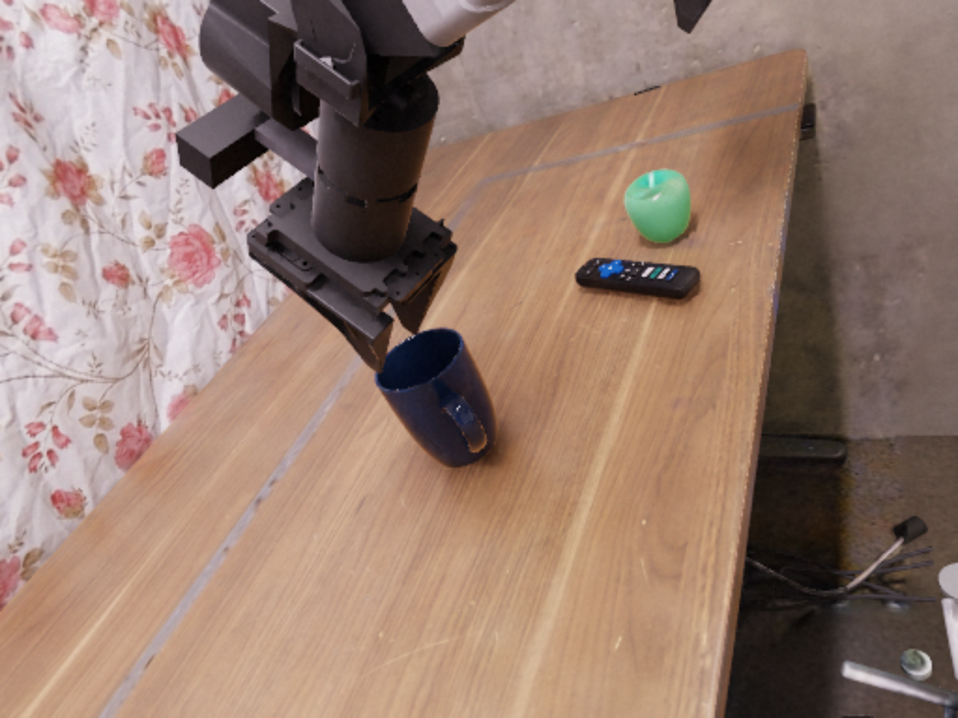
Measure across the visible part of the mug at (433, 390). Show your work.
Physical span ~ 12.5 cm
Endpoints: (407, 338), (470, 463)
Span in pixels = sqrt((470 - 407)**2 + (463 - 338)**2) = 140 px
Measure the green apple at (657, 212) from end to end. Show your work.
Physical span ~ 7.7 cm
Endpoints: (657, 170), (657, 242)
Span in pixels = 242 - 170 = 72 px
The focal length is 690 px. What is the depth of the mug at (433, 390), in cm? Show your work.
Depth = focal length * physical span / span in pixels = 690 * 12.5 / 140 = 61.6 cm
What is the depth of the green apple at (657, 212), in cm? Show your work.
Depth = focal length * physical span / span in pixels = 690 * 7.7 / 72 = 73.8 cm
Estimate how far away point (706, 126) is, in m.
0.970
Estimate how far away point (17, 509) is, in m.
0.747
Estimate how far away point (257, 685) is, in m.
0.518
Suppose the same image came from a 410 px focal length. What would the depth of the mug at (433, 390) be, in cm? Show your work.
Depth = focal length * physical span / span in pixels = 410 * 12.5 / 140 = 36.6 cm
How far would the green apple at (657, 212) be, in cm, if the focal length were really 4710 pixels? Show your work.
Depth = focal length * physical span / span in pixels = 4710 * 7.7 / 72 = 503.7 cm
